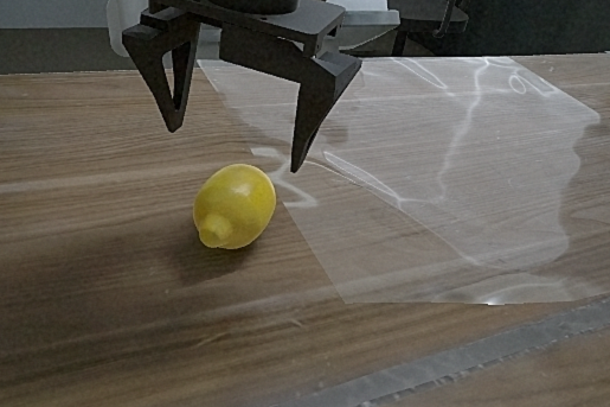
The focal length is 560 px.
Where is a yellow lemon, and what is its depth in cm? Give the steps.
Position in the image: (226, 214)
Edge pixels: (207, 181), (259, 233)
Size in the image = sqrt((259 - 207)^2 + (233 - 181)^2) = 74 px
Real size: about 5.3 cm
Distance = focal length * real size / size in the image = 560 * 5.3 / 74 = 40.1 cm
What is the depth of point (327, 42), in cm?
106.2
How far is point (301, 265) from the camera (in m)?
0.422
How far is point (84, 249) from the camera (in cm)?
40.4
